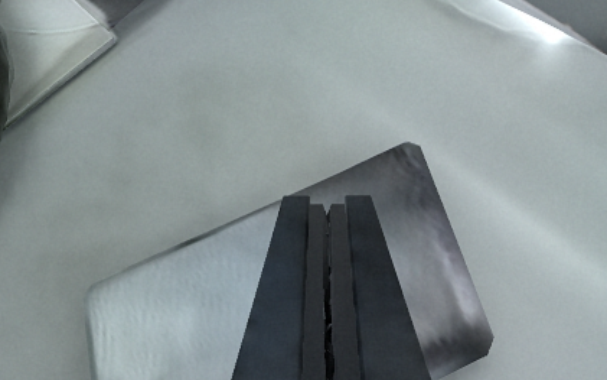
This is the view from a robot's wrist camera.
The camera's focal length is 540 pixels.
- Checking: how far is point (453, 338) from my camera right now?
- About 17.0 centimeters.
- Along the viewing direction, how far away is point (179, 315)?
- About 19.0 centimeters.
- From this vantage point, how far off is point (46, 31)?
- About 27.2 centimeters.
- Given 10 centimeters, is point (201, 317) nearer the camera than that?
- Nope.
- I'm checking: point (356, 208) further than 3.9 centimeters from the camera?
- Yep.
